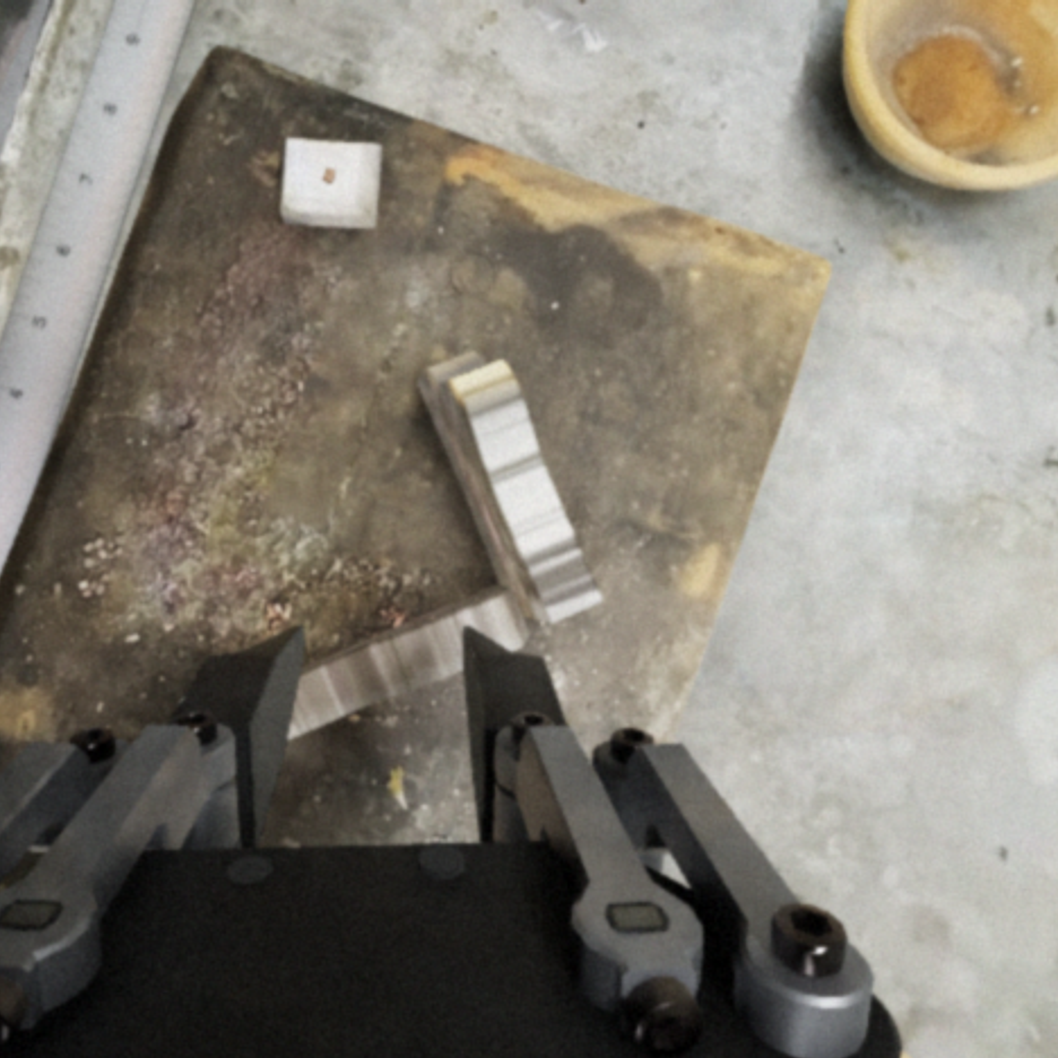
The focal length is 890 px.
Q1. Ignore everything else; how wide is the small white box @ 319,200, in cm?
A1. 3.0 cm

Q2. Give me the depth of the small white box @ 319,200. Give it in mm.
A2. 269 mm

